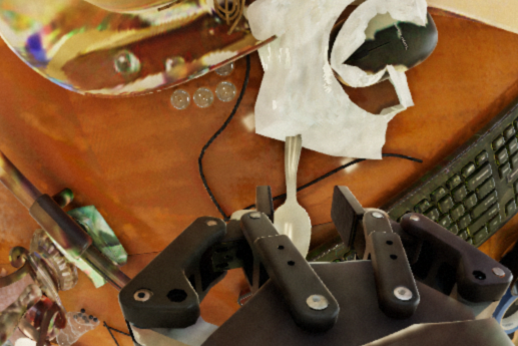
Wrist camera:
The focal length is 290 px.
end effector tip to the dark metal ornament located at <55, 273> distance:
28.5 centimetres.
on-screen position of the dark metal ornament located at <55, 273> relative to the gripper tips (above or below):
Below.
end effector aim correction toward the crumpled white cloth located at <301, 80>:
0.7 centimetres right, 6.7 centimetres up.
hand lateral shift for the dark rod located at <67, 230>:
19.2 centimetres left.
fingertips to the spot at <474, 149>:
19.8 centimetres.
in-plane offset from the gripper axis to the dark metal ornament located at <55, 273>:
24.9 centimetres left, 12.7 centimetres down.
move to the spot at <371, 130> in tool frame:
6.7 centimetres right, 3.0 centimetres up, 6.3 centimetres forward.
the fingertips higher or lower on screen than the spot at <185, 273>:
Higher.
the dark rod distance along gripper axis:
3.6 centimetres.
